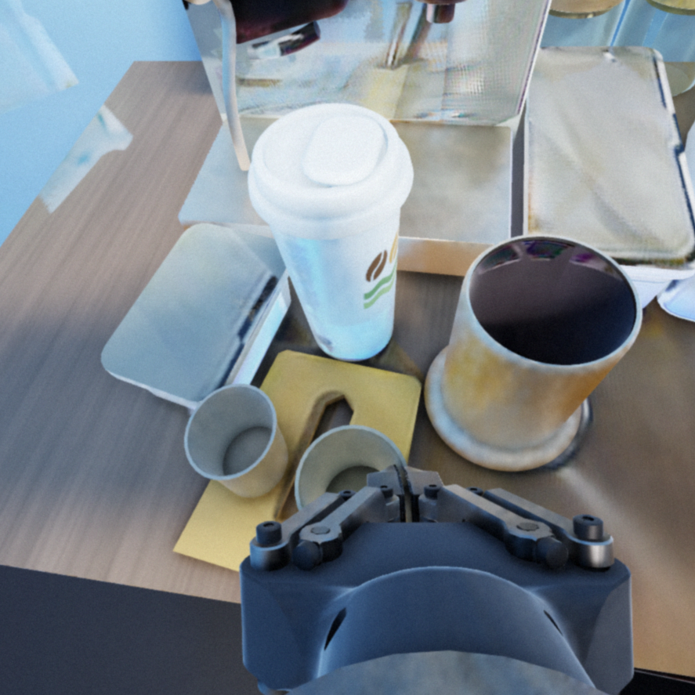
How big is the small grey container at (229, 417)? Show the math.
Actual size ≈ 7.7 cm
Endpoints: (216, 389), (251, 497)
Size in the image = √((251 - 216)² + (497 - 389)²) = 114 px
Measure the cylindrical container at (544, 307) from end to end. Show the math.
Actual size ≈ 15.8 cm
Endpoints: (458, 453), (589, 244)
Size in the image = √((589 - 458)² + (453 - 244)²) = 247 px
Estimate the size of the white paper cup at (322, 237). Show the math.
Actual size ≈ 15.2 cm
Endpoints: (310, 328), (340, 103)
Size in the image = √((340 - 310)² + (328 - 103)²) = 227 px
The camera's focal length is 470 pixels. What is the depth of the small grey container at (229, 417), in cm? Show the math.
Depth = focal length × actual size / size in the image = 470 × 7.7 / 114 = 31.7 cm
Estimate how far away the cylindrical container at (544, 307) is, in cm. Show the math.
Depth = focal length × actual size / size in the image = 470 × 15.8 / 247 = 30.1 cm
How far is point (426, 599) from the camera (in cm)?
7.9
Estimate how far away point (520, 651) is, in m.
0.067
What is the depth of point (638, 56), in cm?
43.9
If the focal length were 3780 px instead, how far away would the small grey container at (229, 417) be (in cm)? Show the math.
Depth = focal length × actual size / size in the image = 3780 × 7.7 / 114 = 255.3 cm
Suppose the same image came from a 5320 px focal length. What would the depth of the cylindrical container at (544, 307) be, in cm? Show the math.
Depth = focal length × actual size / size in the image = 5320 × 15.8 / 247 = 340.3 cm
